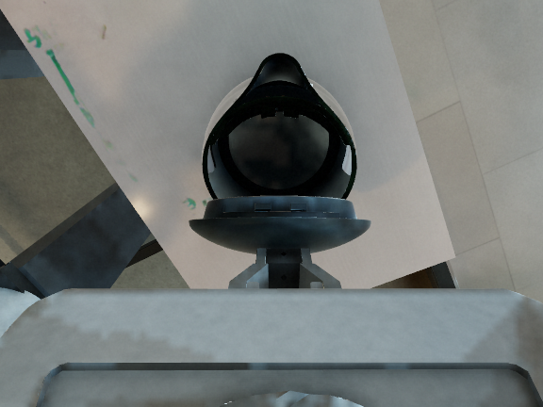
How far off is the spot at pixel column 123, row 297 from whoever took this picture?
5.2 inches
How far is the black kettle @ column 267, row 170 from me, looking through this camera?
16.9 inches
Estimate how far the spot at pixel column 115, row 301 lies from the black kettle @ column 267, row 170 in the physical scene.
12.4 inches
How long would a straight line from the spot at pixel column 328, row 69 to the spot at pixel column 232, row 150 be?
6.1 inches
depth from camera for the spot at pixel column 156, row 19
15.4 inches
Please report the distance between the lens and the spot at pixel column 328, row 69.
16.1 inches
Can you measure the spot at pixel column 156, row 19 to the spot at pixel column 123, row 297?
14.5 inches
